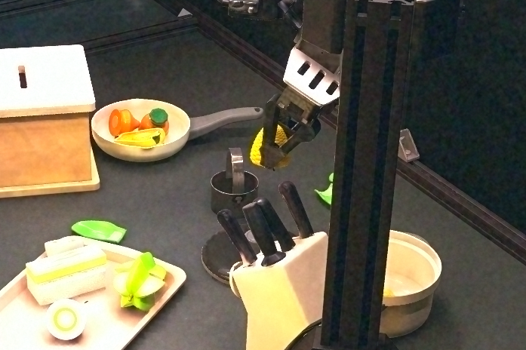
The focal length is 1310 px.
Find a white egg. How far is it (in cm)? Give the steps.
Pixel: (68, 323)
Opposite edges: (66, 298), (66, 340)
Size in pixels = 340 - 298 = 42 px
True size ≈ 3.9 cm
Depth = focal length * true size / size in pixels = 1310 * 3.9 / 42 = 121.6 cm
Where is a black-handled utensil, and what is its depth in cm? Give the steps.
Pixel: (252, 211)
Opposite edges: (246, 205), (275, 263)
Size in pixels = sqrt((275 - 246)^2 + (263 - 205)^2) = 65 px
True size ≈ 5.7 cm
Depth = focal length * true size / size in pixels = 1310 * 5.7 / 65 = 114.9 cm
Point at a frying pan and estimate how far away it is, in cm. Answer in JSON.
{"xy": [182, 132], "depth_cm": 157.2}
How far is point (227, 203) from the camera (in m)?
1.42
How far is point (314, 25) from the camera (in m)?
0.81
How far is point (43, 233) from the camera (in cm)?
139.3
